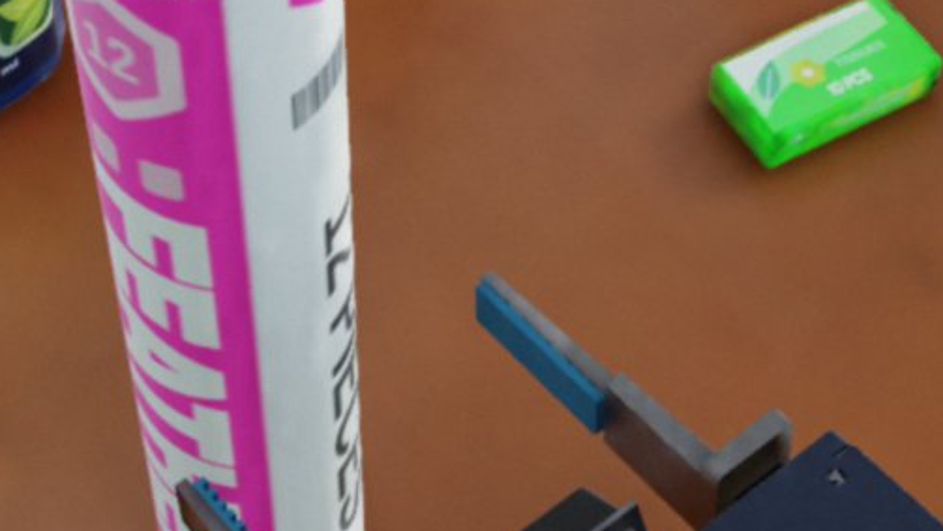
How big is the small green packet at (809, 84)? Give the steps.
Physical size: about 8.8 cm
Edges: (729, 122), (917, 33)
Size in pixels = sqrt((917 - 729)^2 + (122 - 33)^2) = 208 px
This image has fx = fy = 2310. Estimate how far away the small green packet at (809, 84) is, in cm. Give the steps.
Depth = focal length * physical size / size in pixels = 2310 * 8.8 / 208 = 97.7 cm
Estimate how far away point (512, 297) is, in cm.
62.1
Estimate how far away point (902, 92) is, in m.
0.954
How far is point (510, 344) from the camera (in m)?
0.624
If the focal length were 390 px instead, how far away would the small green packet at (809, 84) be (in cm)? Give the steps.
Depth = focal length * physical size / size in pixels = 390 * 8.8 / 208 = 16.5 cm
